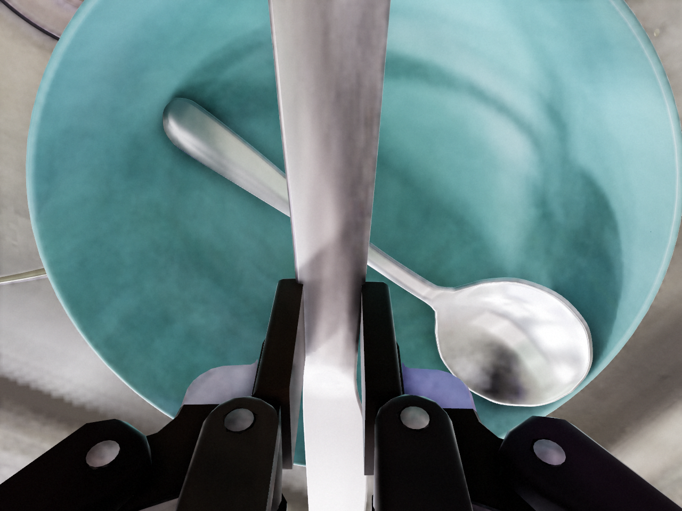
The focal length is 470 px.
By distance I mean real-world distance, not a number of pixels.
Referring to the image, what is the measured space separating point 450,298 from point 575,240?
0.049 m

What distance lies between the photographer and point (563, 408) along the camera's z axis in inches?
9.60

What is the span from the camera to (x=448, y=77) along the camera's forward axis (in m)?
0.158

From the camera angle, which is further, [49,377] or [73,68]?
[49,377]

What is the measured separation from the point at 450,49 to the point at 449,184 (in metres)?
0.050

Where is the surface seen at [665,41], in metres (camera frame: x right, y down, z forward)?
(0.109, -0.072, 0.159)

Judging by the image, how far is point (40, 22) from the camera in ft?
0.546

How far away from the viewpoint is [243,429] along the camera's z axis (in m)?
0.070

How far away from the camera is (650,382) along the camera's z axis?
0.767 feet

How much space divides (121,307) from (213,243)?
0.142 feet

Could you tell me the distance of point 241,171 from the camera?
152mm

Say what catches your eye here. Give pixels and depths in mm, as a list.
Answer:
- utensil (482, 326): 157 mm

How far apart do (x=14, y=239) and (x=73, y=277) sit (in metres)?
0.088

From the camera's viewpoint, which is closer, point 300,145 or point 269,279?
point 300,145

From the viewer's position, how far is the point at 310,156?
3.64 inches

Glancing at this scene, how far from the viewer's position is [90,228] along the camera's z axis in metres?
0.146

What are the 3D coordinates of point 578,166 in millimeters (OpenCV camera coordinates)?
(75, -28, 150)

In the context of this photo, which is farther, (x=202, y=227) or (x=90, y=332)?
(x=202, y=227)
